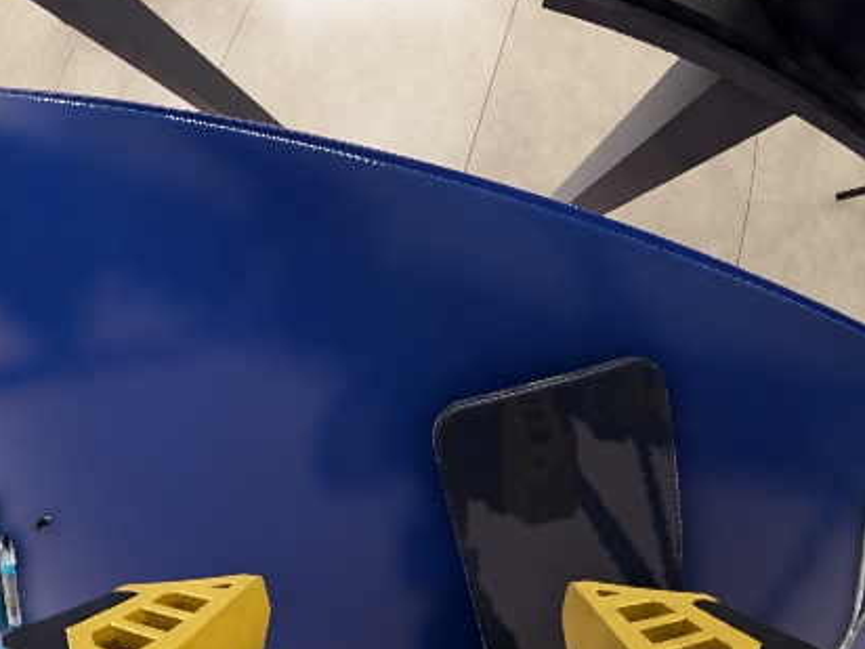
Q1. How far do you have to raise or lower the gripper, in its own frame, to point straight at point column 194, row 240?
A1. 9.4 centimeters up.

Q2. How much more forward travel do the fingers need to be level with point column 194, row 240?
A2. Approximately 5.3 centimeters.

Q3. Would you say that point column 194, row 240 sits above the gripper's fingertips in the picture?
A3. Yes.

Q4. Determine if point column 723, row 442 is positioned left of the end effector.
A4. No.

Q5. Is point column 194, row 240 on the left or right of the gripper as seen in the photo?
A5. Left.

